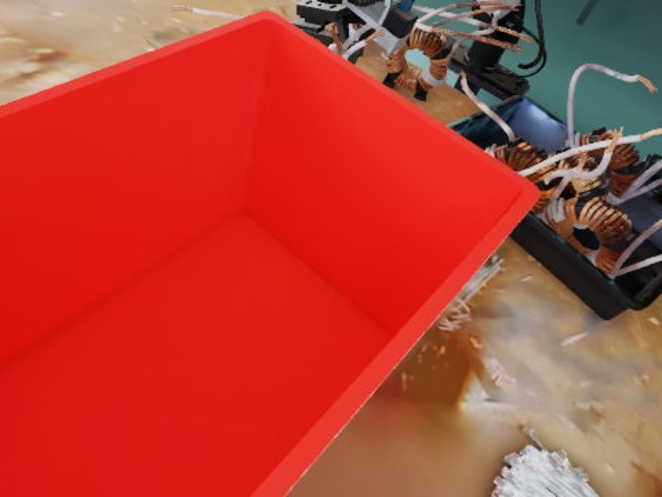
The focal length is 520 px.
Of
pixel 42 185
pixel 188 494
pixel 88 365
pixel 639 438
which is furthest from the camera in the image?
pixel 639 438

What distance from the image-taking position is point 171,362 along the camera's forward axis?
536 millimetres

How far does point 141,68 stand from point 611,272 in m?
0.62

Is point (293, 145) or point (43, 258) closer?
point (43, 258)

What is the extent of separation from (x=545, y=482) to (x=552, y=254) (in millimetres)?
316

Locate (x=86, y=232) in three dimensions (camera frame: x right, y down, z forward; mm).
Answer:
(-227, -15, 471)

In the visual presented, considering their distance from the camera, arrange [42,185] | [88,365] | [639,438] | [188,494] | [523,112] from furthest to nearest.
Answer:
[523,112]
[639,438]
[88,365]
[188,494]
[42,185]

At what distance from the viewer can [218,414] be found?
51.5 centimetres

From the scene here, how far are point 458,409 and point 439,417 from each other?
27 millimetres

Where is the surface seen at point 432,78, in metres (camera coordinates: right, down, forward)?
(0.172, -0.292, 0.900)

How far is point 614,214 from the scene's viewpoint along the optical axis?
2.220 feet

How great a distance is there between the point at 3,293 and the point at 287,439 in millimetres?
295

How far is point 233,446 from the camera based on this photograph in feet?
1.64

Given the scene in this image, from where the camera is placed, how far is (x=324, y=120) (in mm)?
514

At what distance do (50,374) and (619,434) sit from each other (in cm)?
63.0

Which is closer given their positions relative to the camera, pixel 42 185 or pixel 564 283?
pixel 42 185

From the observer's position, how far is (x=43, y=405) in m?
0.48

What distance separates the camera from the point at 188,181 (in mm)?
550

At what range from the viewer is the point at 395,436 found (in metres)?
0.55

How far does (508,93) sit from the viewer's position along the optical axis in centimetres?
101.5

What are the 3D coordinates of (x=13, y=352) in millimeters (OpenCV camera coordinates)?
(-311, 102, 493)

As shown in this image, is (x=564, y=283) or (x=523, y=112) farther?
(x=523, y=112)

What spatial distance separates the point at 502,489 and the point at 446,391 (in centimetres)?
11.8
